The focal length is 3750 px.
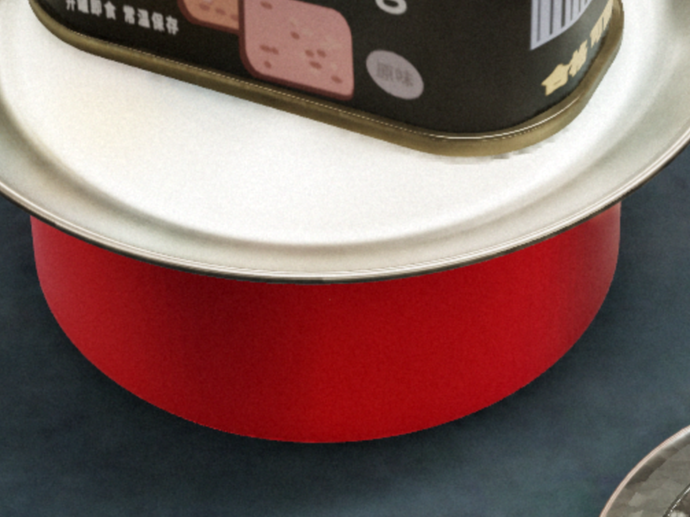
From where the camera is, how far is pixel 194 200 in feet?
1.919

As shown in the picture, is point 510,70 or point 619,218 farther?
point 619,218

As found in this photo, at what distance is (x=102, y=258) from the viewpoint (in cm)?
60.1

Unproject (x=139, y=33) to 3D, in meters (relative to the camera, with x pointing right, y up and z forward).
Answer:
(-0.033, 0.036, 0.602)

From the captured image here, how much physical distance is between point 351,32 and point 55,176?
52mm

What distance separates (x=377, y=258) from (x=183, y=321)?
0.042 m

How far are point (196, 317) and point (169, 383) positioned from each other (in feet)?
0.062

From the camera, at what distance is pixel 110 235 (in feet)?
1.861

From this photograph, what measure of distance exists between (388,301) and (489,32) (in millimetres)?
47

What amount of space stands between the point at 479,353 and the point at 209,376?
1.72 inches

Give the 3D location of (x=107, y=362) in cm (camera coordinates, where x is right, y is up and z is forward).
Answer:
(-3.9, -1.7, 61.9)

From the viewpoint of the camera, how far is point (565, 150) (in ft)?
1.941

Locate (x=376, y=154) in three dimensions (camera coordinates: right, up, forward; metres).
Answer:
(0.005, 0.016, 0.592)

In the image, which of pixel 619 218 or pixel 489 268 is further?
pixel 619 218

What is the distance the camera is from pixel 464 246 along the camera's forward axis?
0.570 meters

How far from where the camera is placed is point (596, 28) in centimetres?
59.4

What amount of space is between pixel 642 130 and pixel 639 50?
2.3 cm

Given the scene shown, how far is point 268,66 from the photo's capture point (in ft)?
1.949

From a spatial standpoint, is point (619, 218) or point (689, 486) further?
point (619, 218)

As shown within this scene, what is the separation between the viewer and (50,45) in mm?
612

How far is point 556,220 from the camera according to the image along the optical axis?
567 mm
